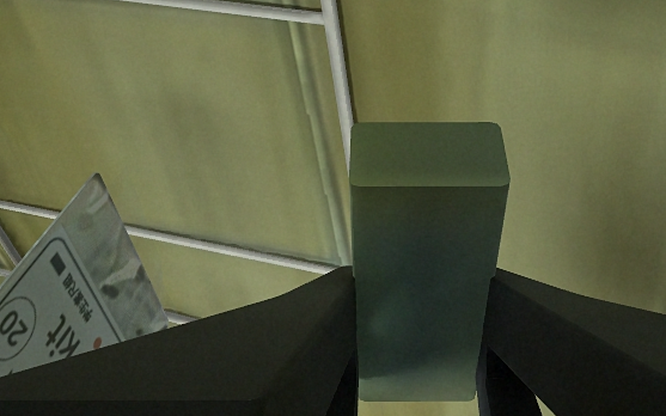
Operator: Is the green eraser at [446, 219] nearer to the camera than point [187, 242], or the other way round?
Robot: The green eraser at [446, 219] is closest.
Operator: Looking at this photo, would you say point [405, 325] is nearer to the camera than point [609, 325]? Reply YES or NO.
Robot: NO
Operator: Tell me if point [584, 364] is farther away than point [403, 287]. Reply YES or NO.
Robot: NO
Operator: If I'm looking through this camera, how far away is point [281, 301]?
Robot: About 0.079 m.
Operator: How far off is point [380, 215] from whoever took this picture?
Robot: I'd say 0.092 m.
